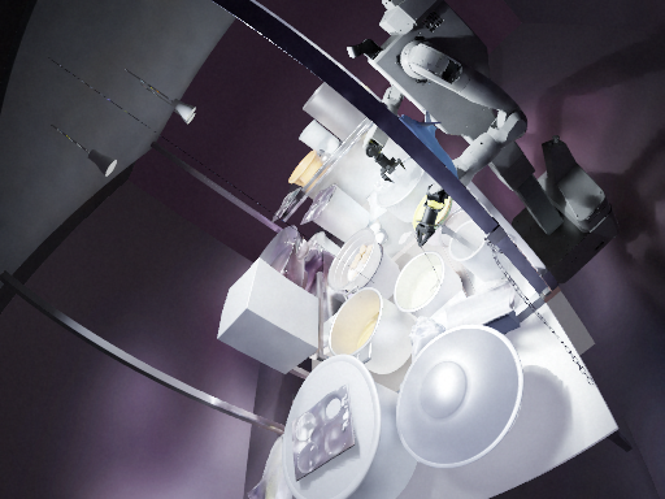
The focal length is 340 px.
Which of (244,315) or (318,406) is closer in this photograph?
(318,406)

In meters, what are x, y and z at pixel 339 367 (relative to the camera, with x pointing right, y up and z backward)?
(0.026, -0.426, -1.189)

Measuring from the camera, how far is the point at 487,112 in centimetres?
123.4

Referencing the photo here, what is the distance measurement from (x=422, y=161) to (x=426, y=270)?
81.2 cm

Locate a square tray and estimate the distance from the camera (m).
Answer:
[330,428], 1.025 m

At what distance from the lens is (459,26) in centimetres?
104.2

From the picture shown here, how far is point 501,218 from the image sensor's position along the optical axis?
1190mm

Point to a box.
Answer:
(279, 316)

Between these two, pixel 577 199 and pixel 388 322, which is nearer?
pixel 388 322

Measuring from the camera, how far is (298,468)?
1.02 metres

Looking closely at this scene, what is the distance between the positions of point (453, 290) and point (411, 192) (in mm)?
646

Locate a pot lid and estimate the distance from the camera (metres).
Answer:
(440, 394), 0.819 metres

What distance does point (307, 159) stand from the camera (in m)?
2.65

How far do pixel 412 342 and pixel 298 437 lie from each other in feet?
1.80

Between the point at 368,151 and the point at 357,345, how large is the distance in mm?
934

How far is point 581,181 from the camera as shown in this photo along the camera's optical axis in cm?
137.7

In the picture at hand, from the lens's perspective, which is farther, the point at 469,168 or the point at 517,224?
the point at 517,224

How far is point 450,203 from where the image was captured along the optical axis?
57.32 inches

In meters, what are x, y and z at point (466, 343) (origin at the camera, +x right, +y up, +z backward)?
(0.385, -0.270, -0.900)

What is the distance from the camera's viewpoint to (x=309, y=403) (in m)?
1.21
